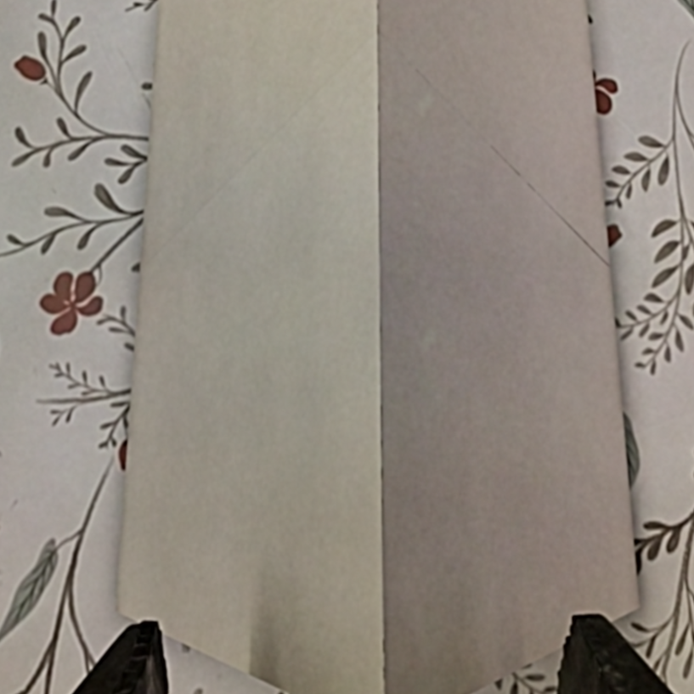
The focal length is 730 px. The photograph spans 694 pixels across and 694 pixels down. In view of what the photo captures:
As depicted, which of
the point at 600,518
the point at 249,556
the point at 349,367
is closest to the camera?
the point at 349,367

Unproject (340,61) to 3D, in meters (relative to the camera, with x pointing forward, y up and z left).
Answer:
(0.115, 0.045, 0.001)

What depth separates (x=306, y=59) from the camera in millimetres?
127

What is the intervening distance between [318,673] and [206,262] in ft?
0.302

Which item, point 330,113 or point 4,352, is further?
point 4,352

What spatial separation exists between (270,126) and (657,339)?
0.130 meters

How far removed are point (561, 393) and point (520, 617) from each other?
0.172ft

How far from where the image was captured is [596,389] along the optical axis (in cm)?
18.1

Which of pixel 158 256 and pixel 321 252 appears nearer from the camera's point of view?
pixel 321 252

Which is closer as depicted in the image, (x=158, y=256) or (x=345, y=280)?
(x=345, y=280)

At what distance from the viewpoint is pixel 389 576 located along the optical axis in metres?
0.090

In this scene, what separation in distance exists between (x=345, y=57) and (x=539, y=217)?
6.5 cm

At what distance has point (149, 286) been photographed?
0.203m

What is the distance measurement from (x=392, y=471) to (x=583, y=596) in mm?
82

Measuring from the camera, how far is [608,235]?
0.213 metres

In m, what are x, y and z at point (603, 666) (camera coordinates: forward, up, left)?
(0.082, -0.036, -0.029)

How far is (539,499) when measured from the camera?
138 millimetres

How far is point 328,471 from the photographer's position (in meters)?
0.104

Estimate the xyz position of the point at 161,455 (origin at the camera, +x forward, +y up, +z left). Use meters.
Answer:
(0.175, -0.026, 0.044)

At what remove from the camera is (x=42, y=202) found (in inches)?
8.70

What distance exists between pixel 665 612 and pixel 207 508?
12.6 centimetres

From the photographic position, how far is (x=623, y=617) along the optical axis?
190 millimetres

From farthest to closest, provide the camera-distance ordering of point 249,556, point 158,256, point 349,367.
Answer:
point 158,256
point 249,556
point 349,367
